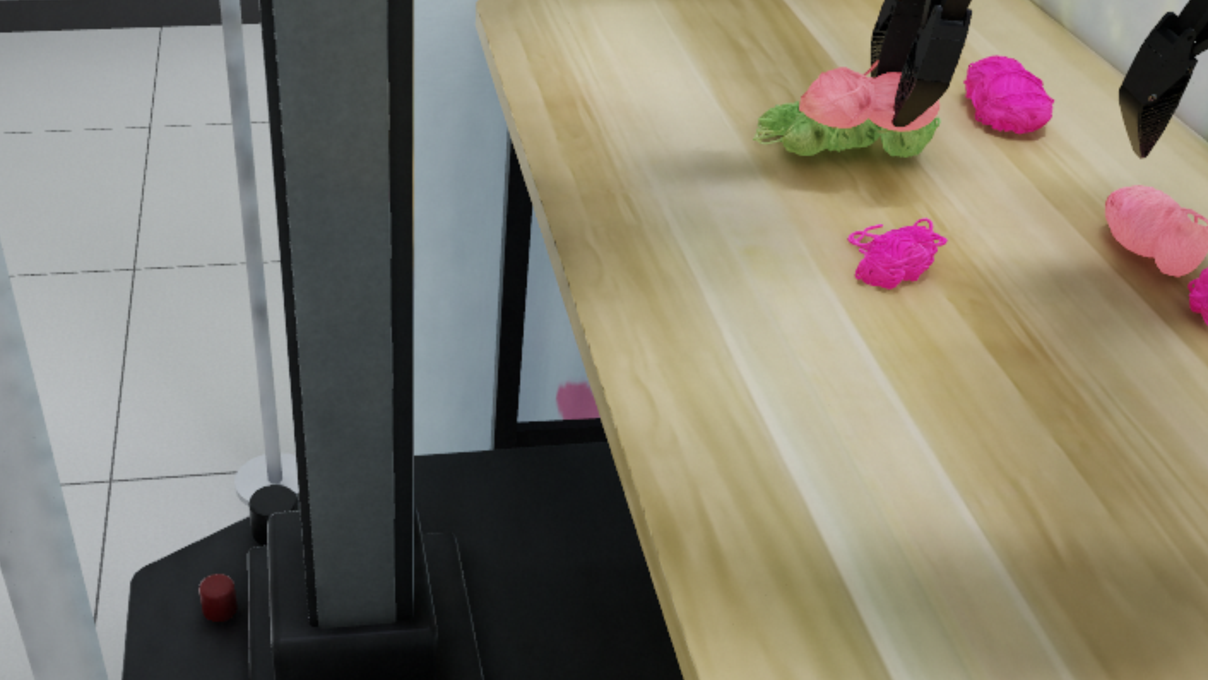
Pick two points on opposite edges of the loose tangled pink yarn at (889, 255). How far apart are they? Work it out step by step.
Real span ~ 6.0 cm
Opposite edges: (860, 261), (942, 245)
Apparent span = sqrt((942 - 860)**2 + (261 - 245)**2) = 84 px
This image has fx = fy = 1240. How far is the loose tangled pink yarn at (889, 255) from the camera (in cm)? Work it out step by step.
Distance = focal length * real span / apparent span = 1240 * 6.0 / 84 = 88.6 cm
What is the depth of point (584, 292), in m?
0.885
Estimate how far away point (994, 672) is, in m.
0.622
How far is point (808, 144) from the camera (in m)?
1.028
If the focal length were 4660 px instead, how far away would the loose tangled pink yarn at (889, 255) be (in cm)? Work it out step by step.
Distance = focal length * real span / apparent span = 4660 * 6.0 / 84 = 332.9 cm
